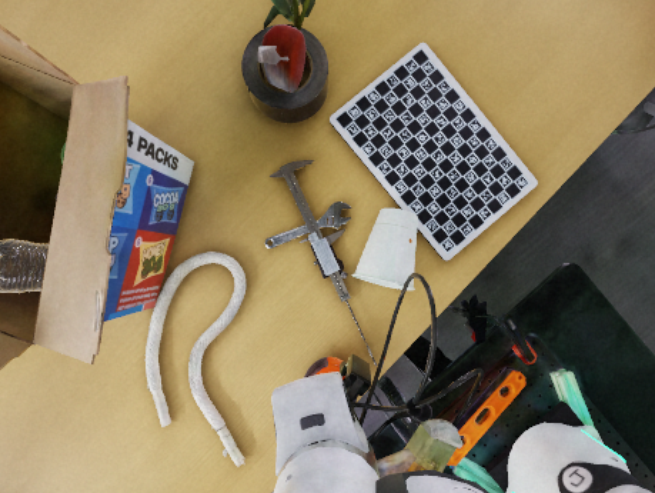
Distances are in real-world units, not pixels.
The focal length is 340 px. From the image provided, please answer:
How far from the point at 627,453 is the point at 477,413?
0.292 meters

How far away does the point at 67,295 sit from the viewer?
0.982 ft

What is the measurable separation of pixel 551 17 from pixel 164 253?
73.2 cm

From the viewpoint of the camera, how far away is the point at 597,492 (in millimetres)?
384

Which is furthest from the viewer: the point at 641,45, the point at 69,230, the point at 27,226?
the point at 641,45

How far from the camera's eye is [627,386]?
57.0 centimetres

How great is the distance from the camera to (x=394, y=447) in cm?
56.0

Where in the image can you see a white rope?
(173, 280)

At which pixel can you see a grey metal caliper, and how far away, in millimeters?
[328,257], 538 millimeters

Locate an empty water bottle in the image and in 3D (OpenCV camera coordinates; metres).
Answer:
(12, 257), at (-0.338, 0.015, 0.387)

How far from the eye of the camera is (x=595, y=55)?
57.7 centimetres

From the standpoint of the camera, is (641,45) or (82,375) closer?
(82,375)

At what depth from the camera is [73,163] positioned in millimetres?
316

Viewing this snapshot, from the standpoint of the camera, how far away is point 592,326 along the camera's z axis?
57.9 cm

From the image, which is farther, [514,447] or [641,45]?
[641,45]

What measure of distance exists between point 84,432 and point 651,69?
3.582ft

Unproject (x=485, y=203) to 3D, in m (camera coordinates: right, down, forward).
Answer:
(0.259, -0.067, 0.552)

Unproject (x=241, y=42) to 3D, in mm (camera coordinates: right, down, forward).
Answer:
(-133, -321, 578)

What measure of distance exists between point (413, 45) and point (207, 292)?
519 millimetres

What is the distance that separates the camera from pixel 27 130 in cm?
46.2
